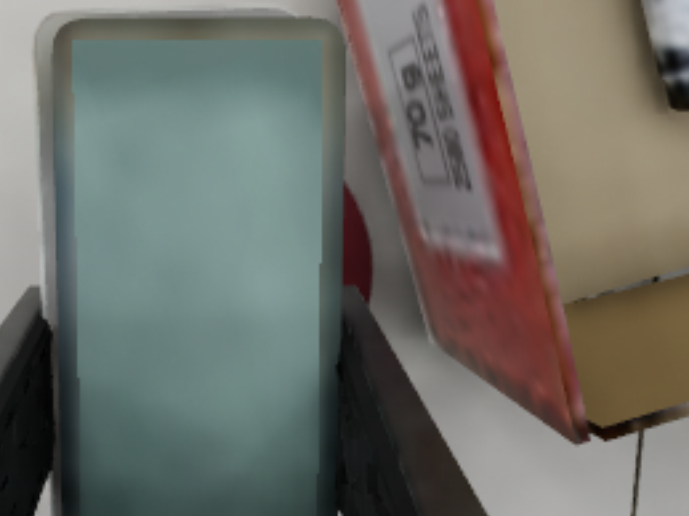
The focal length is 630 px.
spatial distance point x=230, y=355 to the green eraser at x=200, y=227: 0.7 in
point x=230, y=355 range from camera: 3.4 in
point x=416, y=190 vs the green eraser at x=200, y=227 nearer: the green eraser at x=200, y=227
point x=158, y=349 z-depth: 3.3 in
